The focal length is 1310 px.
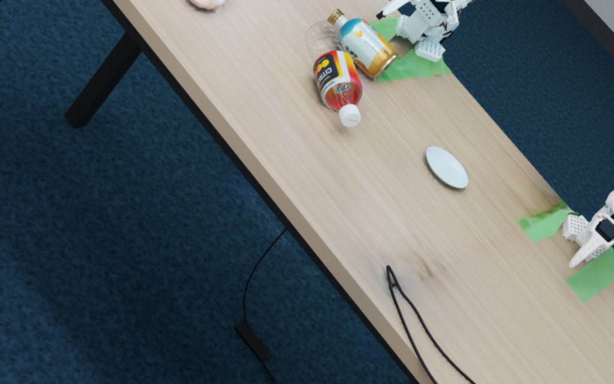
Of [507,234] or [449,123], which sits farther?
[449,123]

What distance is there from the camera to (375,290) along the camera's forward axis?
1.845 metres

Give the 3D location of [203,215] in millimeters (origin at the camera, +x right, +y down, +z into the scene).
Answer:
(-232, 53, 2931)

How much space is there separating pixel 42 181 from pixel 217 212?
45.7 centimetres

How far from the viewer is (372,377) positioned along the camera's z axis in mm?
2919

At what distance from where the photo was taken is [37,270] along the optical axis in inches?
98.25

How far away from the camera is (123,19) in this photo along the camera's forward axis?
202.1 centimetres

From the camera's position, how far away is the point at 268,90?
202.8cm

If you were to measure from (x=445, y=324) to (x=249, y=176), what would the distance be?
364 mm

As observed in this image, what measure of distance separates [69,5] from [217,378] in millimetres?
1065

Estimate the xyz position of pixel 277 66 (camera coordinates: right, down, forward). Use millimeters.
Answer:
(-47, -200, 2095)

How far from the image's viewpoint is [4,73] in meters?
2.830

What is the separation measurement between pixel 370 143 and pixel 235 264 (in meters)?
0.847

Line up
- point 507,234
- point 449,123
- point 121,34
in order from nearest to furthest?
point 507,234, point 449,123, point 121,34

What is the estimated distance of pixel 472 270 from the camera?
2.046 m

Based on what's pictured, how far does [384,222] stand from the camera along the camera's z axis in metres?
1.981

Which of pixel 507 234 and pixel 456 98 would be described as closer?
pixel 507 234
